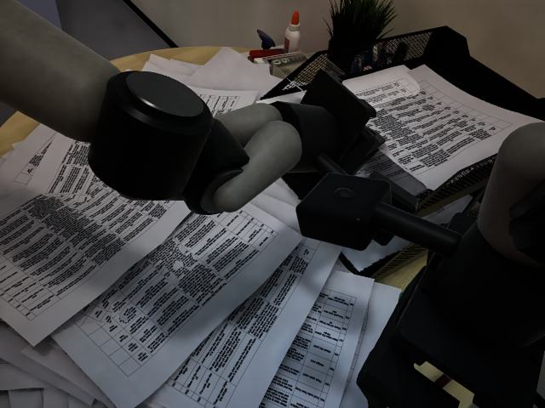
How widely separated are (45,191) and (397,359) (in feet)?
1.687

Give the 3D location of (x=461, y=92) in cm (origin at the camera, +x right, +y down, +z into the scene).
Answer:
(27.8, -16.5, 61.6)

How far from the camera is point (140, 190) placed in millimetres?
248

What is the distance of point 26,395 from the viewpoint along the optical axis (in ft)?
1.307

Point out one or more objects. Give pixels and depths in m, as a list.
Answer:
- green potted plant (348, 22): 0.776 m
- white printed sheet (233, 240): 0.525 m

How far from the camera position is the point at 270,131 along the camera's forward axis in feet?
1.001

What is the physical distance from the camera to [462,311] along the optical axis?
0.199 metres

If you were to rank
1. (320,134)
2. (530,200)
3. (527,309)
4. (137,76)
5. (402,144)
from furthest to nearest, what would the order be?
(402,144)
(320,134)
(137,76)
(527,309)
(530,200)

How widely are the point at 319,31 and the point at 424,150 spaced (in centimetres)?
64.0

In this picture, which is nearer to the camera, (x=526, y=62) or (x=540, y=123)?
(x=540, y=123)

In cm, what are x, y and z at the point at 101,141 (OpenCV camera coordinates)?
(-9.7, -3.6, 23.9)

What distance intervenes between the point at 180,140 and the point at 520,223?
169 millimetres

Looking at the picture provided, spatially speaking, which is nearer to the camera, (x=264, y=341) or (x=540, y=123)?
(x=540, y=123)

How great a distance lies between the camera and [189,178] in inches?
11.08

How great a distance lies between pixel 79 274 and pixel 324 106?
0.329m

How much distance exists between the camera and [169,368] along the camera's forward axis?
1.369 feet

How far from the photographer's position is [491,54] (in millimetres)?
732

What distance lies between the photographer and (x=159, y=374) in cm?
41.2
